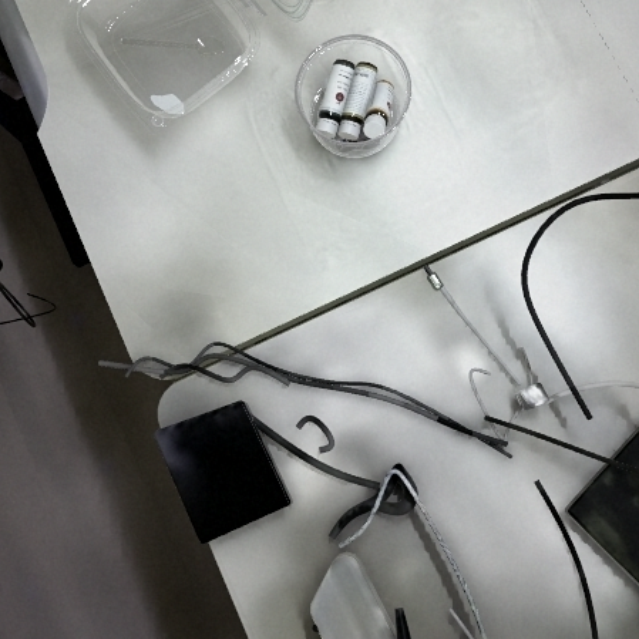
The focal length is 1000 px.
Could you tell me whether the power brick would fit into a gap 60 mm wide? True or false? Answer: false
